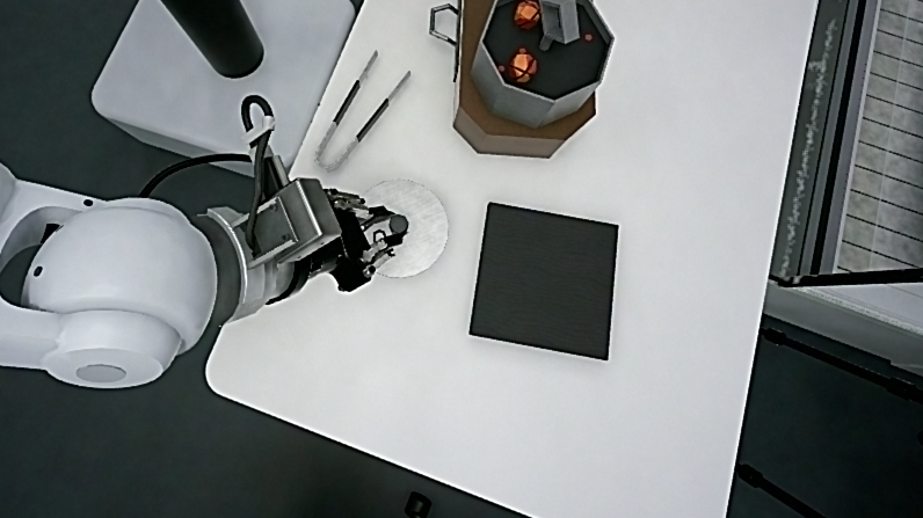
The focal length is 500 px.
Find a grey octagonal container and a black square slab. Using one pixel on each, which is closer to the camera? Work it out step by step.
Grey octagonal container: at (582, 58), depth ~ 52.6 cm
Black square slab: at (544, 254), depth ~ 59.3 cm
Comparison: 52.6 < 59.3
Answer: grey octagonal container
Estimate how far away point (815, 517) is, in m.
0.897
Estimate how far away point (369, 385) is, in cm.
56.9
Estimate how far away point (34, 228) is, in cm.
27.4
